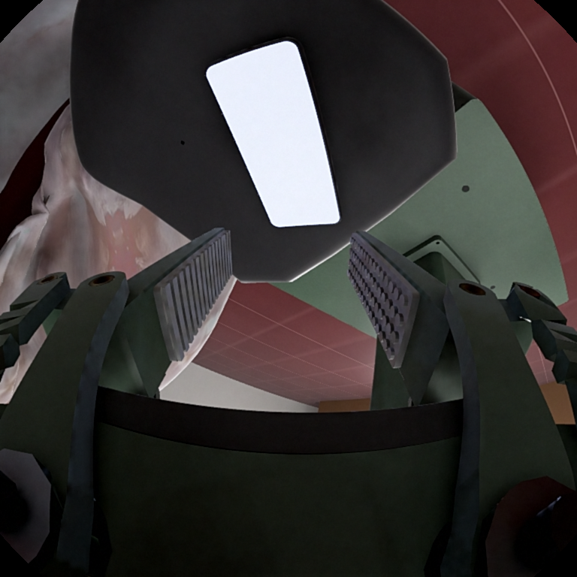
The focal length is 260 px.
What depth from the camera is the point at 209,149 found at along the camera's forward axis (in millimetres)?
195

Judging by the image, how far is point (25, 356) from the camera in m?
0.306

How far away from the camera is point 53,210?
274mm

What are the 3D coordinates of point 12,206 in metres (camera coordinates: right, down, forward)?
(-0.497, -0.148, 0.261)

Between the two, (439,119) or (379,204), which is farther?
(379,204)

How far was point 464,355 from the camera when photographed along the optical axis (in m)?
0.028

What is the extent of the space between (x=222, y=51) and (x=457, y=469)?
0.216 meters

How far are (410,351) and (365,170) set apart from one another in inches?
6.74

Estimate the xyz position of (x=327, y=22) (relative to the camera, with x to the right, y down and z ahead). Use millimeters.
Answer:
(24, -161, 98)

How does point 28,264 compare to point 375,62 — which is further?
point 28,264

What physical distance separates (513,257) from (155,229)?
2.061 ft

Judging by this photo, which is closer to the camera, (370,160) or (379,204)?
(370,160)

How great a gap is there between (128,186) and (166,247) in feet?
0.538

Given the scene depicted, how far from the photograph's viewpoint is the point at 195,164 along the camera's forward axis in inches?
8.28

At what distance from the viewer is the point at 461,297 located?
0.039m

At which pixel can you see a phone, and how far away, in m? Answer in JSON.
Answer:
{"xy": [289, 173], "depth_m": 0.194}

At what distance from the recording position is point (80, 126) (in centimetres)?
17.9

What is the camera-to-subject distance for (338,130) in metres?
0.162
